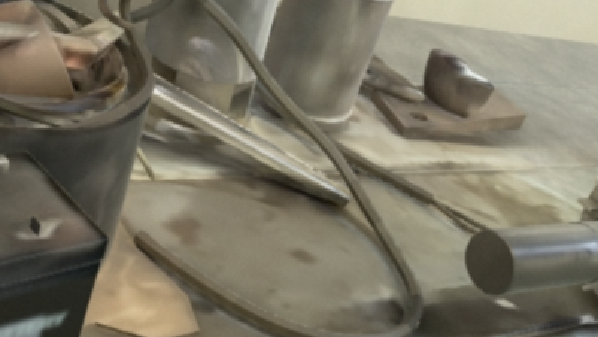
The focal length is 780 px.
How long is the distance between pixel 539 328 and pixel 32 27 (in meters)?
0.37

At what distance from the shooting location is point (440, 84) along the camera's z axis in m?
0.77

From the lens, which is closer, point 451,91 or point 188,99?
point 188,99

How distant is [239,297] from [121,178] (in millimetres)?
93

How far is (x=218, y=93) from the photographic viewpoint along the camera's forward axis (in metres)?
0.57

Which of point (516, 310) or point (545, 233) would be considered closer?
point (545, 233)

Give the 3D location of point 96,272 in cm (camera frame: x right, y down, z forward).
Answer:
(-7.5, 3.8, 29.6)

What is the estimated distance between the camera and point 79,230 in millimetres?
289

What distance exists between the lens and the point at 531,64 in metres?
1.08

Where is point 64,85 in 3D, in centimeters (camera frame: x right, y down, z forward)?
(-11.1, -3.9, 37.2)

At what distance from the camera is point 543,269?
0.44 meters

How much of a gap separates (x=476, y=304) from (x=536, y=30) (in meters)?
1.04

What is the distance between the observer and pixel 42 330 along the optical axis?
29.6cm

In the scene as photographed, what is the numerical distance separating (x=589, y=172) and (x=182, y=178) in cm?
45.8

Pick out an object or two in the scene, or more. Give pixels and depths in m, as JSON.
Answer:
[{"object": "metal strip", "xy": [288, 167], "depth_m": 0.551}, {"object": "brown plate", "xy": [416, 117], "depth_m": 0.751}]

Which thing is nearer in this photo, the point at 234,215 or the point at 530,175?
the point at 234,215

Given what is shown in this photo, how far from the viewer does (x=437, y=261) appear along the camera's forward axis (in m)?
0.55

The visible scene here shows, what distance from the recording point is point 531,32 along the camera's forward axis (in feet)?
4.72
